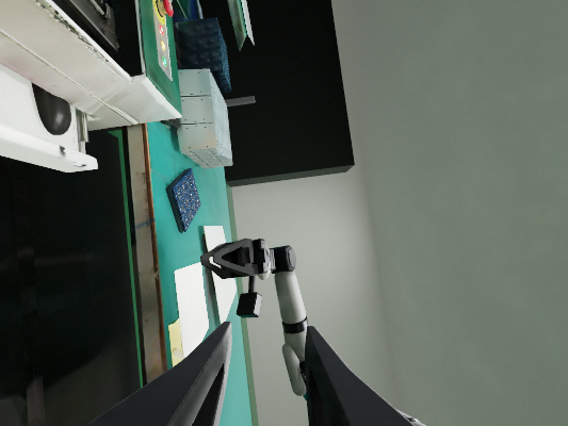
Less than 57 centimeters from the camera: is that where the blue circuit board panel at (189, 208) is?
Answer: No.
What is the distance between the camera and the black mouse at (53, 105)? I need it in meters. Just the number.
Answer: 0.468
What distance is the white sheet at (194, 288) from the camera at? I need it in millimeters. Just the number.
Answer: 826
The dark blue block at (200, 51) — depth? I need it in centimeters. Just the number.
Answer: 91.5
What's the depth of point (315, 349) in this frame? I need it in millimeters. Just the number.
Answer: 84
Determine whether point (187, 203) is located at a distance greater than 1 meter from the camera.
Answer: No.
